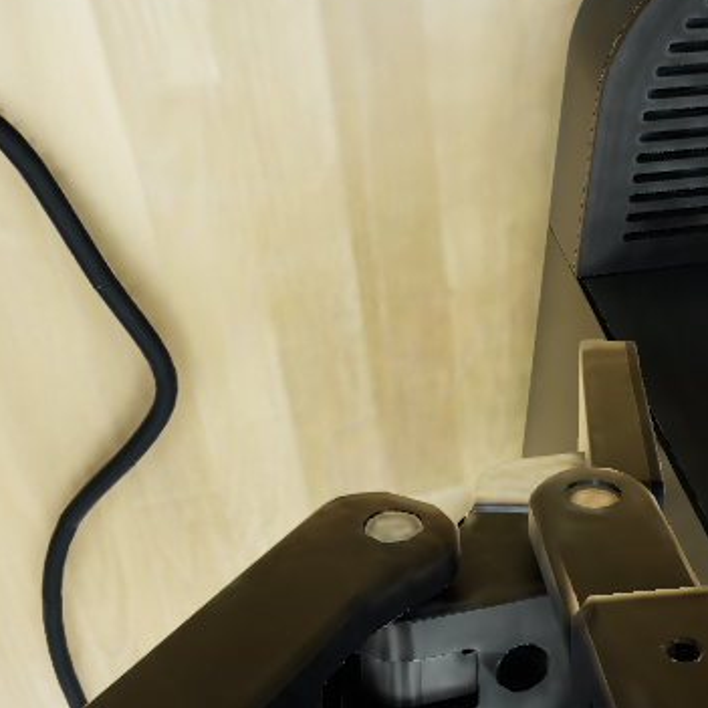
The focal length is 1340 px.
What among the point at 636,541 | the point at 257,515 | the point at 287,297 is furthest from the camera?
the point at 257,515

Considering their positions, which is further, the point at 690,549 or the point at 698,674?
the point at 690,549

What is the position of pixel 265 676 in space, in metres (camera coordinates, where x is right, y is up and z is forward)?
(-0.007, -0.024, 0.102)

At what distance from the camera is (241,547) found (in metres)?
0.459

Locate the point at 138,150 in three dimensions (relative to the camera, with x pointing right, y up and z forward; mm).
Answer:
(-56, 53, 352)

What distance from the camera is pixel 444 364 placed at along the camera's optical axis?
1.385ft

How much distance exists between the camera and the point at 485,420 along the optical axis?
44.2 cm

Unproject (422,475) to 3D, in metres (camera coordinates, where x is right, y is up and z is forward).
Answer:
(0.023, -0.041, 0.453)

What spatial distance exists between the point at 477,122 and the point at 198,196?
0.256 feet

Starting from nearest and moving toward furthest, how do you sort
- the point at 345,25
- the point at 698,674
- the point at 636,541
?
1. the point at 698,674
2. the point at 636,541
3. the point at 345,25

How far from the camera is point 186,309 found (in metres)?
0.389

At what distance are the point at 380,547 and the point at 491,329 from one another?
30.2 cm

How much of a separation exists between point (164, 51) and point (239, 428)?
5.20 inches

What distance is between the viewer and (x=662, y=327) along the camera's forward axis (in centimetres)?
35.2

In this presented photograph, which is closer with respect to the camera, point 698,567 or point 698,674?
point 698,674

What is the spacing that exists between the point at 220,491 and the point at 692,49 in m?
0.208

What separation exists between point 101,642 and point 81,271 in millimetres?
161

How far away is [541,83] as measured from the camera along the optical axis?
0.361m

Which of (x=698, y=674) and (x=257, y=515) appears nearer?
(x=698, y=674)

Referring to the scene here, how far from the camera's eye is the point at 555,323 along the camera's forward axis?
393mm

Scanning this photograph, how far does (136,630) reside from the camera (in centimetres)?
47.7

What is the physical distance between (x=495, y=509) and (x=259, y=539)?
1.087 feet

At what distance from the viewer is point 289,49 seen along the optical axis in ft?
1.119
